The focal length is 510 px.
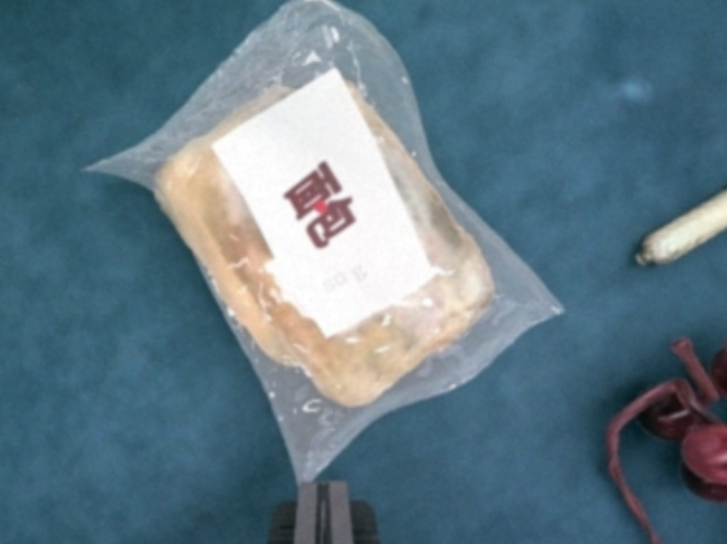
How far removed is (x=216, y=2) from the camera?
0.680 feet

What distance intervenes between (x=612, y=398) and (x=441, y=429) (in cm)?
7.0

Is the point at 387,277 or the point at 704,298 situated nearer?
the point at 387,277

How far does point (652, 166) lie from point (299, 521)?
19.4cm

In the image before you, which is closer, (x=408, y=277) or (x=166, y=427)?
(x=408, y=277)

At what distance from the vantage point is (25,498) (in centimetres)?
19.1

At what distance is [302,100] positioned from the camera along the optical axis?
15.8 centimetres

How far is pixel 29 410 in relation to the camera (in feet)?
0.63

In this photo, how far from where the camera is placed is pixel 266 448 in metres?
0.20

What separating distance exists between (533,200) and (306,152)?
10.4 centimetres

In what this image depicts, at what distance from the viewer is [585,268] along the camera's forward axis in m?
0.21

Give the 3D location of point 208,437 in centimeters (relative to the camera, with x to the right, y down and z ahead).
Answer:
(-6.3, 6.6, 19.9)

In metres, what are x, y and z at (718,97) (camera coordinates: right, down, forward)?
(0.144, -0.071, 0.223)

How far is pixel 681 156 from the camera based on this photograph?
0.724 feet

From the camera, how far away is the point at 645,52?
0.727 feet

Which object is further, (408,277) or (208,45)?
(208,45)

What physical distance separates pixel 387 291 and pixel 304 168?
1.79 inches

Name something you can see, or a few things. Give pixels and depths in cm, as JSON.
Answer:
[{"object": "bread", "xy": [399, 281], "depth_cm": 15.5}]
